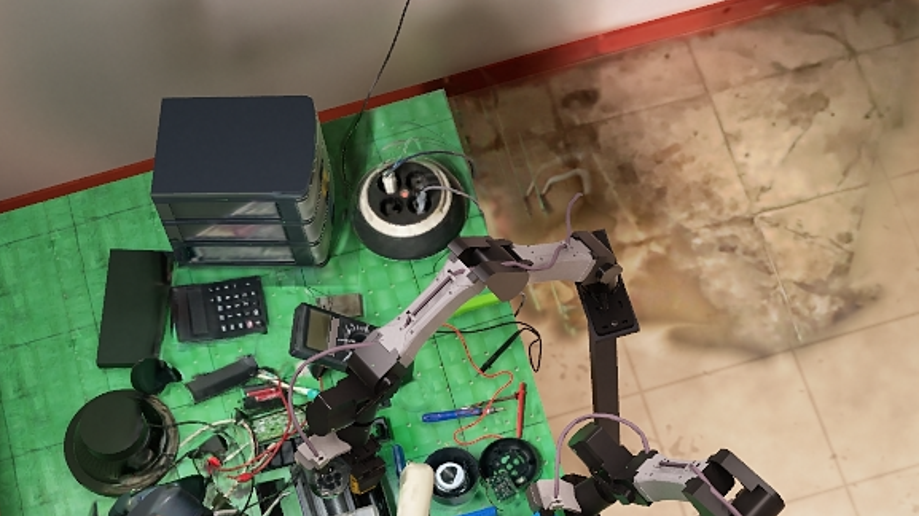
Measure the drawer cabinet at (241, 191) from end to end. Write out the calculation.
True size ≈ 31.1 cm
Edge pixels: (240, 95), (243, 265)
Size in pixels = √((243 - 240)² + (265 - 95)²) = 170 px
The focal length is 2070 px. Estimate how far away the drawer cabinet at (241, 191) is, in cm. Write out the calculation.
Distance = focal length · true size / size in pixels = 2070 · 31.1 / 170 = 378.7 cm
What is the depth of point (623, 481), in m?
3.190
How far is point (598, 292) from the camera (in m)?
3.576
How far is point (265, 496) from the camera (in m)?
3.479
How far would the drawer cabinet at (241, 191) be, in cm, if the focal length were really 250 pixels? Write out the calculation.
Distance = focal length · true size / size in pixels = 250 · 31.1 / 170 = 45.7 cm
